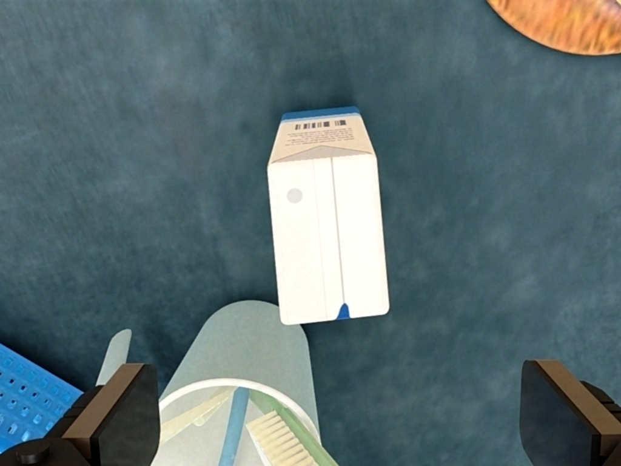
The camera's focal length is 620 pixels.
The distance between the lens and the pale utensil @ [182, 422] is 23.7 cm.
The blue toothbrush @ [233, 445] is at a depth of 29.7 cm.
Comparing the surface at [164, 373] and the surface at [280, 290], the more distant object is the surface at [164, 373].
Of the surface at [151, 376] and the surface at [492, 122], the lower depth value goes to the surface at [151, 376].
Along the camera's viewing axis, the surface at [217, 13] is 30.0 cm out.
